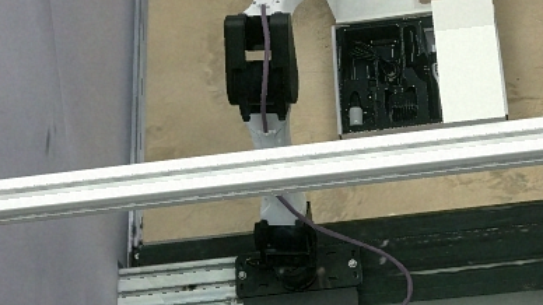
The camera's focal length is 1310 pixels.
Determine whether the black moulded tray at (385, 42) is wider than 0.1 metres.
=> yes
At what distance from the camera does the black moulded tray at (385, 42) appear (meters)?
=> roughly 2.21 metres
